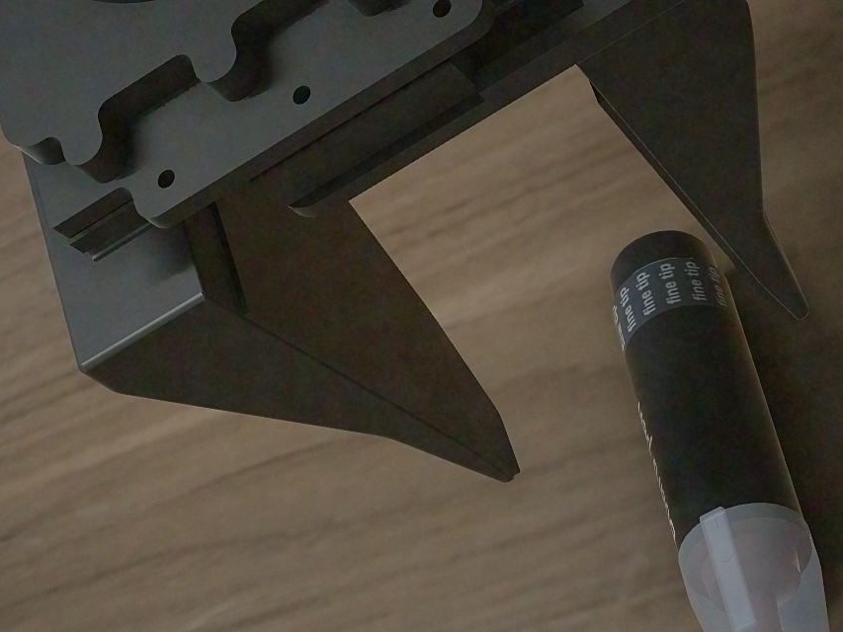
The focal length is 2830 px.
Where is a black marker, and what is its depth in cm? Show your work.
Position in the image: (685, 302)
Edge pixels: (636, 401), (754, 366)
Apparent span = sqrt((754 - 636)^2 + (401 - 366)^2) = 123 px
True span: about 1.9 cm
Distance from the camera = focal length * true span / apparent span = 2830 * 1.9 / 123 = 43.7 cm
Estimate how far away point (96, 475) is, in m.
0.527
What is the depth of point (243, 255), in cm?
36.9
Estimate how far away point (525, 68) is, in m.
0.335
